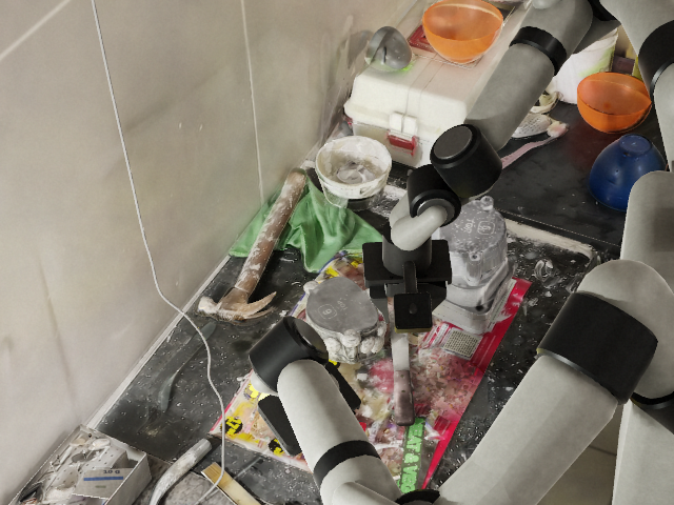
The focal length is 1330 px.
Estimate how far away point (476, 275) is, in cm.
173.3
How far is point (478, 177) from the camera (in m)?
1.438
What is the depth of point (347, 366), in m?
1.777
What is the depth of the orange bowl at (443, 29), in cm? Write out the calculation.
True span ~ 11.7 cm
Edges: (423, 32), (501, 32)
Span in pixels = 501 - 423 = 78 px
Depth = focal length * true span / span in pixels = 1330 * 11.7 / 78 = 199.5 cm
